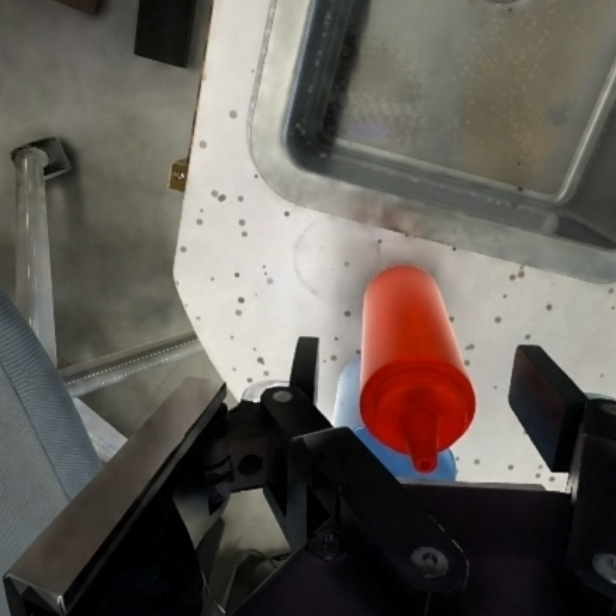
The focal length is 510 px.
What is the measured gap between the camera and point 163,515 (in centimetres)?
8.6

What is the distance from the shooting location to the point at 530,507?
0.09m

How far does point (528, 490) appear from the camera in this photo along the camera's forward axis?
0.308 feet

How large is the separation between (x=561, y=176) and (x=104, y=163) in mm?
683

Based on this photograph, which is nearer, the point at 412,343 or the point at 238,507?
the point at 412,343

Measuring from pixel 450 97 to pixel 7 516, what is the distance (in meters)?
0.47

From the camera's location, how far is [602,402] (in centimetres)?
11.8

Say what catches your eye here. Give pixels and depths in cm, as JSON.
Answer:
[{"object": "red sauce bottle", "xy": [407, 381], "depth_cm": 14.2}]

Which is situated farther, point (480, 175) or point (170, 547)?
point (480, 175)

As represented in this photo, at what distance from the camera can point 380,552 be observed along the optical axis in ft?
0.23

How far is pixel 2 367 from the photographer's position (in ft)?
1.25

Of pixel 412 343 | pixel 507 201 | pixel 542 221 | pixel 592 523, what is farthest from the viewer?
pixel 507 201

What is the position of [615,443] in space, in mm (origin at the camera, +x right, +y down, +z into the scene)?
(58, 26, 94)

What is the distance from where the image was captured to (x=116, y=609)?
2.74 inches

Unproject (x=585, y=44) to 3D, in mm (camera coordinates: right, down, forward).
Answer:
(138, -131, 249)

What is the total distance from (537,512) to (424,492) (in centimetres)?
2.0

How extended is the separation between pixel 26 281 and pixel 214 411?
675 mm

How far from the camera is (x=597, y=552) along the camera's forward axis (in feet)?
0.23
